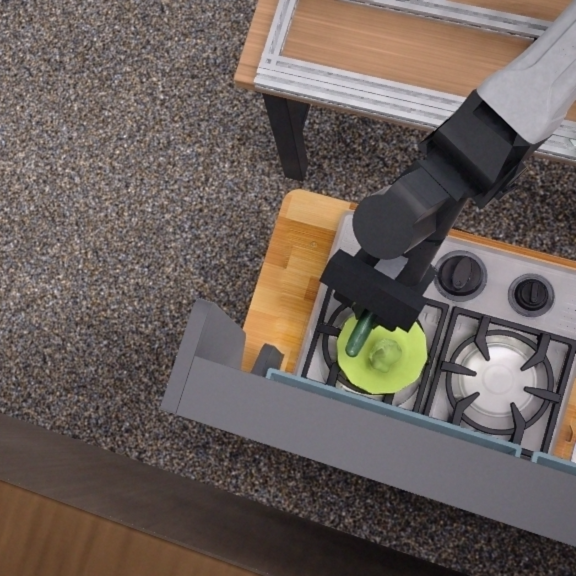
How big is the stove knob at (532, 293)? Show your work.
Actual span ≈ 3.5 cm
Edges: (520, 306), (543, 283)
Span in pixels = √((543 − 520)² + (306 − 283)²) = 33 px
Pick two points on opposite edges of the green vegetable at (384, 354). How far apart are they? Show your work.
Actual span ≈ 3.8 cm
Edges: (372, 367), (396, 342)
Span in pixels = √((396 − 372)² + (367 − 342)²) = 35 px
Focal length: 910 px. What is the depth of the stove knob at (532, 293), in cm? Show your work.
Distance from the camera = focal length × actual span / span in pixels = 910 × 3.5 / 33 = 96.5 cm
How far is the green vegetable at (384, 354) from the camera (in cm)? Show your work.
Distance from the camera = focal length × actual span / span in pixels = 910 × 3.8 / 35 = 98.8 cm
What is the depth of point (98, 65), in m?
1.741
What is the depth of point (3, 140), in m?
1.751
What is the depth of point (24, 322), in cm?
168.5
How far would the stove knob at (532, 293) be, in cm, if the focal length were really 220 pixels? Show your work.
Distance from the camera = focal length × actual span / span in pixels = 220 × 3.5 / 33 = 23.3 cm
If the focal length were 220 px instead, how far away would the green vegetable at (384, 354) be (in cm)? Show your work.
Distance from the camera = focal length × actual span / span in pixels = 220 × 3.8 / 35 = 23.9 cm
